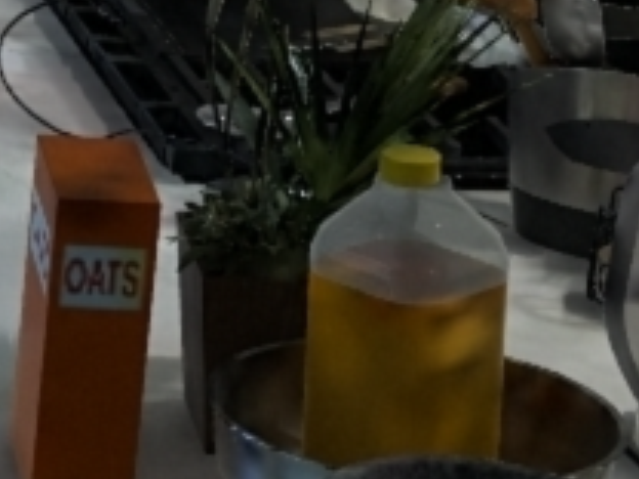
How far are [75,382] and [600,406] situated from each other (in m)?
0.341

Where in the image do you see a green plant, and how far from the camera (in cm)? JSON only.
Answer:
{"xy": [253, 305], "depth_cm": 297.4}

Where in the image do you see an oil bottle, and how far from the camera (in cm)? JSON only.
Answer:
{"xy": [394, 382], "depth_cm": 282.2}

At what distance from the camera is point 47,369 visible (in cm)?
285.2

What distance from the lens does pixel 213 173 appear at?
3.614 metres

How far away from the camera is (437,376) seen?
2823 millimetres

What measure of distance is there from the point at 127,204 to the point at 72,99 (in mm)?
992

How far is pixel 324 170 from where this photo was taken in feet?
9.780

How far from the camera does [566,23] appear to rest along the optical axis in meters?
3.464

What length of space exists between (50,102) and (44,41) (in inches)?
7.70

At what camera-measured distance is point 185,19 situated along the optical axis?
3998mm

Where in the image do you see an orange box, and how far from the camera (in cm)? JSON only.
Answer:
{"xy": [66, 397], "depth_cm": 286.0}

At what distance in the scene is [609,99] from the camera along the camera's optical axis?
3475 mm

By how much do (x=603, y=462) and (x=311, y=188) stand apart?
32.5 cm

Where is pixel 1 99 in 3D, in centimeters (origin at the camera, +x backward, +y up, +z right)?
(-378.5, 11.9, -27.1)

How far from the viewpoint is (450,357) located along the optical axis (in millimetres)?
2826

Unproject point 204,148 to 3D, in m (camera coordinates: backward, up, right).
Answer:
(-3.613, 0.074, -0.094)
